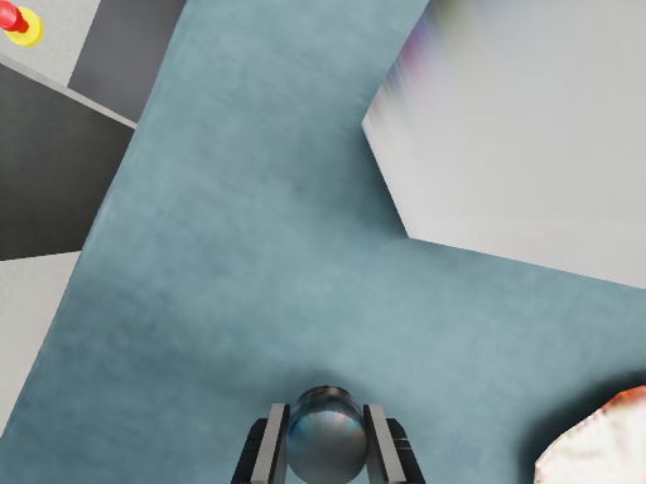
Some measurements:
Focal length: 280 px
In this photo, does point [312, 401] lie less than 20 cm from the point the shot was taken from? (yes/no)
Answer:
yes
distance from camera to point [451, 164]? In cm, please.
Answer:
The distance from the camera to point [451, 164] is 7.3 cm.
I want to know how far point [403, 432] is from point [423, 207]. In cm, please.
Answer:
As the crow flies, point [403, 432] to point [423, 207] is 8.5 cm.
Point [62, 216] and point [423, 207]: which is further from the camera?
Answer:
For point [62, 216] versus point [423, 207], the deeper object is point [62, 216].
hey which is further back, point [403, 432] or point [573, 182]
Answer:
Given point [403, 432] and point [573, 182], the farther one from the lens is point [403, 432].
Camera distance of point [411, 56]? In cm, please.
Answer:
Point [411, 56] lies at roughly 6.9 cm from the camera.
